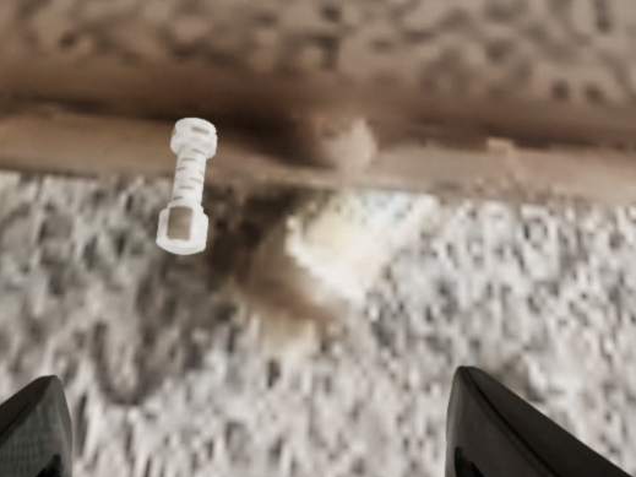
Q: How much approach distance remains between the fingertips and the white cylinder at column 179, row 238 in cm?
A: Approximately 12.8 cm.
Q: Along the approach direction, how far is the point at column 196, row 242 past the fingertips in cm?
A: Approximately 12.9 cm.
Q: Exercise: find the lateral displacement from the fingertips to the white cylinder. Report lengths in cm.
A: Left by 2.9 cm.
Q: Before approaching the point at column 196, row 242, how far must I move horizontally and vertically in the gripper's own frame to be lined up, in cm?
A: Left by 2.3 cm / down by 4.5 cm.
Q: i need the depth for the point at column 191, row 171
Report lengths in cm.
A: Approximately 24.2 cm.
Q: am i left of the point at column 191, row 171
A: No.
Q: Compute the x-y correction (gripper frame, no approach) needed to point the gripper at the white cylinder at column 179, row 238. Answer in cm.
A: Left by 2.9 cm / down by 4.2 cm.
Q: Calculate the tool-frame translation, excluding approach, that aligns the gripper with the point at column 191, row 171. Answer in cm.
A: Left by 2.5 cm / down by 2.6 cm.
